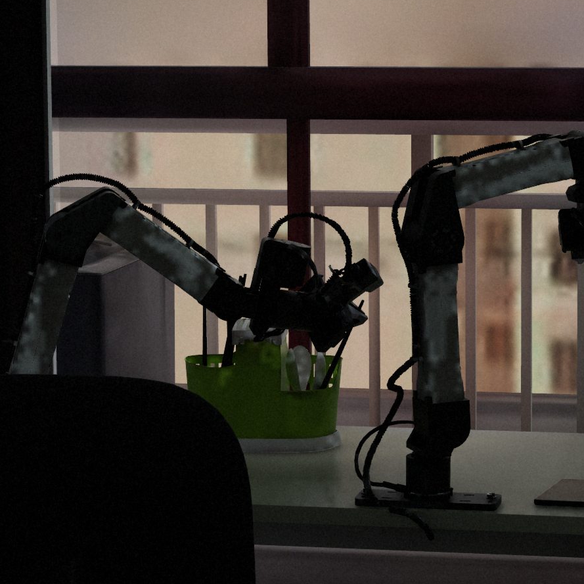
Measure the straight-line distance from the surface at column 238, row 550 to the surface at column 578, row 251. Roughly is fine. 4 feet or so.
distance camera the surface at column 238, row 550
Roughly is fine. 11 feet, roughly.
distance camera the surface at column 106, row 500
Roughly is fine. Roughly 11 feet from the viewpoint.
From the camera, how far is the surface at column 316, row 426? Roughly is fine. Close to 15 feet.
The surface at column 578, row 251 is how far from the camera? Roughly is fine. It's 14 feet away.
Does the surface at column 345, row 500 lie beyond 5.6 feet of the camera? yes
